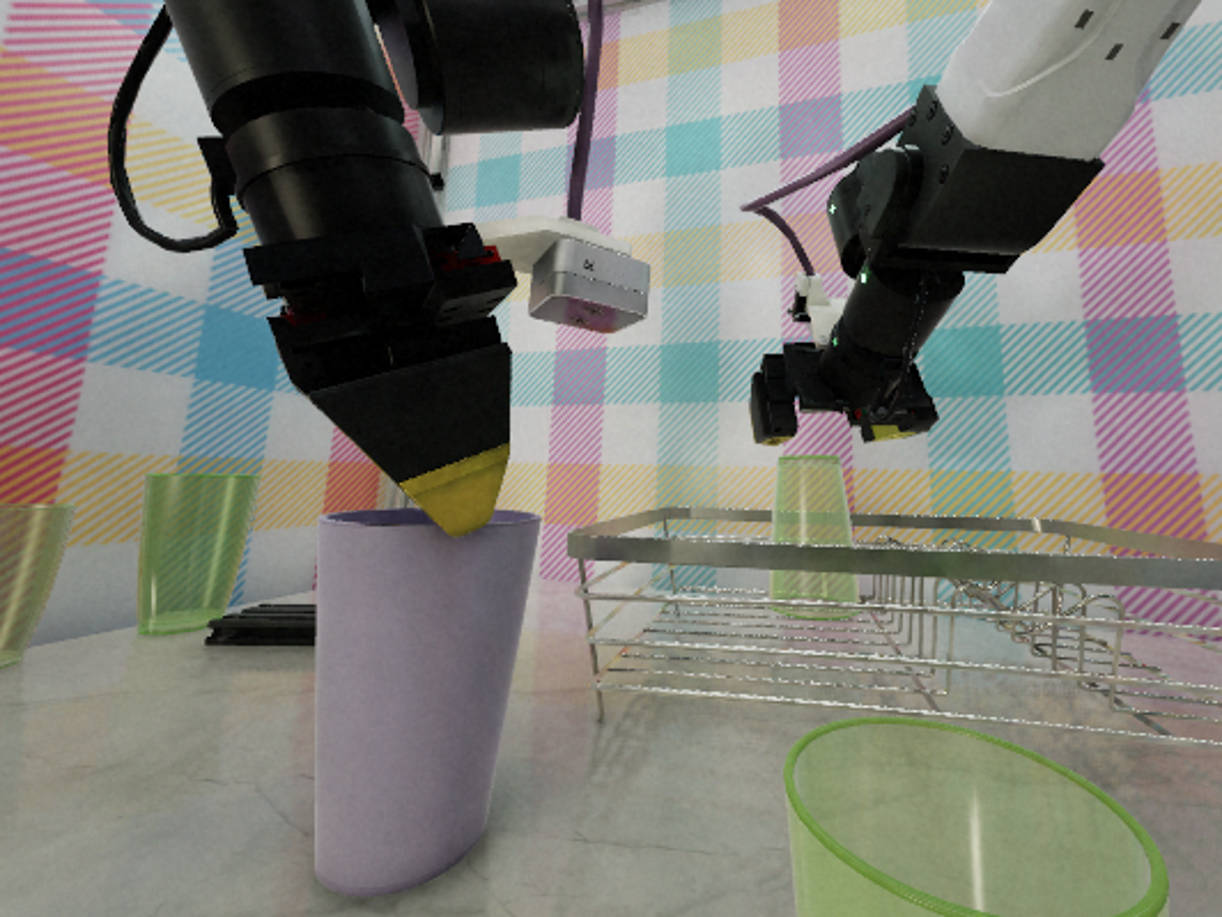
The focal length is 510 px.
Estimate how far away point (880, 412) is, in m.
0.376
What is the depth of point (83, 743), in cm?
27.5
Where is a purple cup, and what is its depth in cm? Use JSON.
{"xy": [387, 784], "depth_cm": 18.0}
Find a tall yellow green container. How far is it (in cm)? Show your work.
Pixel: (184, 511)
Endpoints: (189, 631), (202, 473)
Span in pixels = √((202 − 189)² + (631 − 473)²) = 159 px
True span ≈ 14.2 cm
Distance from the camera = focal length × true span / span in pixels = 510 × 14.2 / 159 = 45.5 cm
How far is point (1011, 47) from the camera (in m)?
0.195
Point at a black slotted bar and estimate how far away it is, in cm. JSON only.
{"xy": [279, 633], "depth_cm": 43.7}
